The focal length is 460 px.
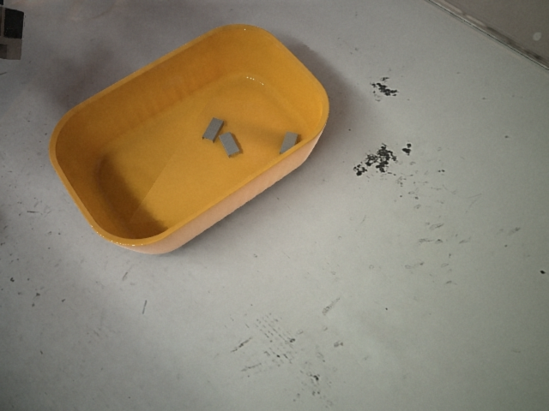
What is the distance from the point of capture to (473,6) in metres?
0.574

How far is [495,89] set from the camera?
0.515 metres

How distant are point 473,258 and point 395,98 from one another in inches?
7.56

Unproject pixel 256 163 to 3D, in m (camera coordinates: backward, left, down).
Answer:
(-0.479, 0.019, -0.044)

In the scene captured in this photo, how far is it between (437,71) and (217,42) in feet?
0.814

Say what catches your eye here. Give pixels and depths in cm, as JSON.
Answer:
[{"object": "yellow container", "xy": [139, 122], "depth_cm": 49.0}]

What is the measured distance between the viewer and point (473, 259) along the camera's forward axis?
0.436 meters

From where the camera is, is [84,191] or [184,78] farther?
[184,78]

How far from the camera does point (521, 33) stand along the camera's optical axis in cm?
55.4

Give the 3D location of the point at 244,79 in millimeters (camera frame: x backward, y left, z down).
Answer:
(-521, 34, -142)

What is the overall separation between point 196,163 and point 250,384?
22.2 centimetres

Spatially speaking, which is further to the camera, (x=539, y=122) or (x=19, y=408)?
(x=539, y=122)

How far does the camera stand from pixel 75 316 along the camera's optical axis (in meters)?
0.421

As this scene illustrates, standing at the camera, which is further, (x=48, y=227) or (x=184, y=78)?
(x=184, y=78)

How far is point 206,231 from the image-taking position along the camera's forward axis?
1.484 ft

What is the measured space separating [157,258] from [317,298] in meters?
0.156

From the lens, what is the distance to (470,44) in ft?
1.778

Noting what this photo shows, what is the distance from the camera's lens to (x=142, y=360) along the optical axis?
404mm
